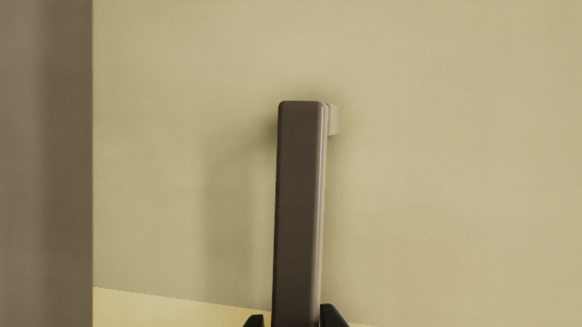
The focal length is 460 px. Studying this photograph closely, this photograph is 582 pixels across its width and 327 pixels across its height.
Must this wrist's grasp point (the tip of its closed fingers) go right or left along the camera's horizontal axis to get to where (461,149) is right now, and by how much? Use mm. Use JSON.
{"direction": "right", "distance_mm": 40}

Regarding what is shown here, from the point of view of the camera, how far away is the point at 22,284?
0.22 meters

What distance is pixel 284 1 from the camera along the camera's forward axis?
11.6cm

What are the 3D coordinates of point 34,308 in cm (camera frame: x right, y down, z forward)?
(-12.0, 6.8, 21.6)

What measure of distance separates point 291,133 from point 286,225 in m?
0.02

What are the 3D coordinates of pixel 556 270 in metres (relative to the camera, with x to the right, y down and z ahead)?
(0.061, 0.024, 0.105)

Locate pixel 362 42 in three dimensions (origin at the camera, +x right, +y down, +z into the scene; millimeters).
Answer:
(17, -29, 112)

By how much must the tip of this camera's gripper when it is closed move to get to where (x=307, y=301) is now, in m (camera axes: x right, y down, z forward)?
(0.003, -0.011, -0.014)

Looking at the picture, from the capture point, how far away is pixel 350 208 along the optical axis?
11.6 cm

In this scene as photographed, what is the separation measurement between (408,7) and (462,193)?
1.79 inches

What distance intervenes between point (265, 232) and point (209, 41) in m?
0.05

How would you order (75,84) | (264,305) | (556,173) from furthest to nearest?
(75,84) → (264,305) → (556,173)

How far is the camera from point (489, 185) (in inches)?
4.23

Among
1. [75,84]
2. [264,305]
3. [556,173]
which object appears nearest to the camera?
[556,173]

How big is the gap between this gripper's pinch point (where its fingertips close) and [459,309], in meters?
0.04

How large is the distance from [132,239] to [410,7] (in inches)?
3.82

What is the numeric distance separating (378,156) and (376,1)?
37 mm

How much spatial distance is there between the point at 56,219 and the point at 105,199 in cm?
9.3

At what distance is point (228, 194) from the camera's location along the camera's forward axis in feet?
0.41

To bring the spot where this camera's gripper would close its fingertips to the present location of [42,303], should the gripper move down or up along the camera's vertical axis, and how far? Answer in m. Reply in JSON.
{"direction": "down", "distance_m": 0.025}

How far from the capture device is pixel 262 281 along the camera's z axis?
12.3cm

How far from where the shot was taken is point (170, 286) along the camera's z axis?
0.13 meters

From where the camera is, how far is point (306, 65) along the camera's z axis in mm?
116

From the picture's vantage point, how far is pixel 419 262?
11.3 centimetres

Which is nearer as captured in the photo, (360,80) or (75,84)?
(360,80)

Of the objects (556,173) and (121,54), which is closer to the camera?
(556,173)
